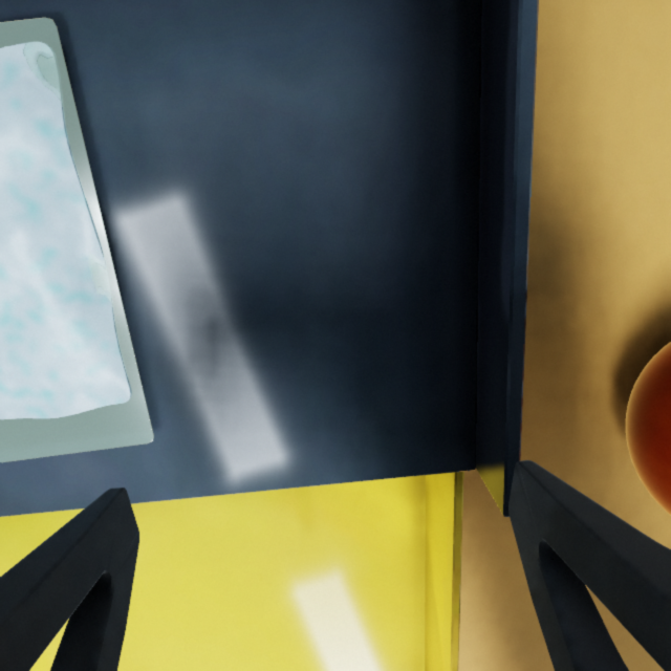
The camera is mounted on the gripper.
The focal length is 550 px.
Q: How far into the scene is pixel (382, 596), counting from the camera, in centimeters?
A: 24.1 centimeters from the camera.
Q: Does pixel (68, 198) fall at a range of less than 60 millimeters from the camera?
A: No.
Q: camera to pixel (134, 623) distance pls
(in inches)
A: 9.4 inches or so.
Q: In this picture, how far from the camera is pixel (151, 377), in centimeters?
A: Roughly 14.9 centimeters from the viewpoint.
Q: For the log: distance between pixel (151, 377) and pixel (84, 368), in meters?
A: Straight line: 0.017 meters.
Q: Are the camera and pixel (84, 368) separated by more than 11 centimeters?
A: Yes.
